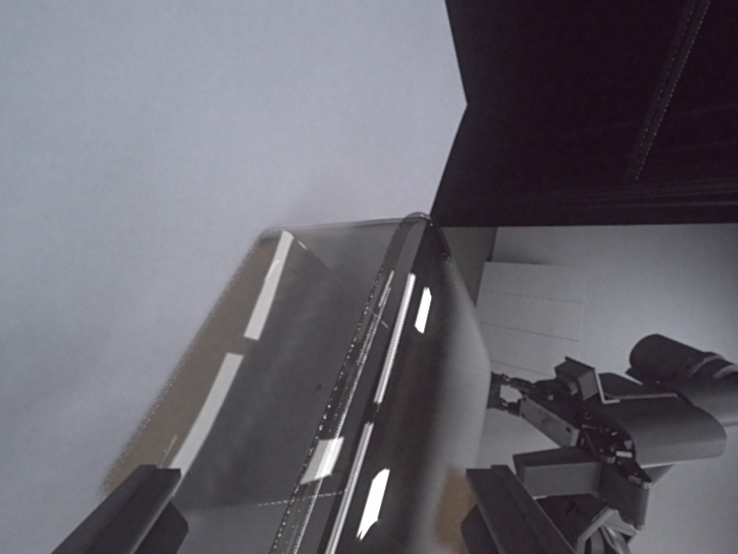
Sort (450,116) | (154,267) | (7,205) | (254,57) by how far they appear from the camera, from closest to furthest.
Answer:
(7,205) → (154,267) → (254,57) → (450,116)

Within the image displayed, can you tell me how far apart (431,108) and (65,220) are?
36.2 cm

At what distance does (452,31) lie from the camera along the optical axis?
1039 millimetres

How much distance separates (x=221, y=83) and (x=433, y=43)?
305 mm

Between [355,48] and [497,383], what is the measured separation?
13.41 inches

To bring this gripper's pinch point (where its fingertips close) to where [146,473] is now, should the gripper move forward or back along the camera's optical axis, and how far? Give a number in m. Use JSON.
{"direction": "back", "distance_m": 0.023}

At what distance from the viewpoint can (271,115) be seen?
0.501ft

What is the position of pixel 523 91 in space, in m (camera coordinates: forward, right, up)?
(1.146, 0.618, 0.768)

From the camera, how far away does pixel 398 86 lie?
26.7cm

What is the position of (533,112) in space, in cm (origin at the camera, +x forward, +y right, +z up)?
(120.9, 69.5, 71.4)

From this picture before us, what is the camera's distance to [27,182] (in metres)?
0.080

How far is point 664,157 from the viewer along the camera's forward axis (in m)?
1.222

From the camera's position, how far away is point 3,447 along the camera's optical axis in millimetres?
81

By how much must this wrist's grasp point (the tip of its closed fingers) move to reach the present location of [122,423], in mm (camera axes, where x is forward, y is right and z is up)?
(17, -94, -3)

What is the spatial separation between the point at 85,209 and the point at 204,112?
0.223 ft

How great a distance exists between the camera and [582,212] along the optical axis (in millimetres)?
1590

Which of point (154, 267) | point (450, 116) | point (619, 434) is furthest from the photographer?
point (450, 116)

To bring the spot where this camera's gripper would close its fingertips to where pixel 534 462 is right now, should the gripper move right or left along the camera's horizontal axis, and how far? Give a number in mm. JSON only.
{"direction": "right", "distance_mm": 125}

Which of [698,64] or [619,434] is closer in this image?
[619,434]

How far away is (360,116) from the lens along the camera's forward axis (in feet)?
0.729

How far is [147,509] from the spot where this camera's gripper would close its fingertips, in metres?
0.050

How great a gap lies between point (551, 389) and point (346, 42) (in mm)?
365

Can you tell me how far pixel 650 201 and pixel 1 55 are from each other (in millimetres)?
1979

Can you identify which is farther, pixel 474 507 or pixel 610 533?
pixel 610 533

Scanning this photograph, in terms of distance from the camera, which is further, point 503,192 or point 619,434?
point 503,192

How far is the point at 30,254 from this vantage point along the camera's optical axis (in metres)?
0.082

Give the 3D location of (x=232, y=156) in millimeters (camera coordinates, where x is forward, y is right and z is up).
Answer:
(136, -75, 65)
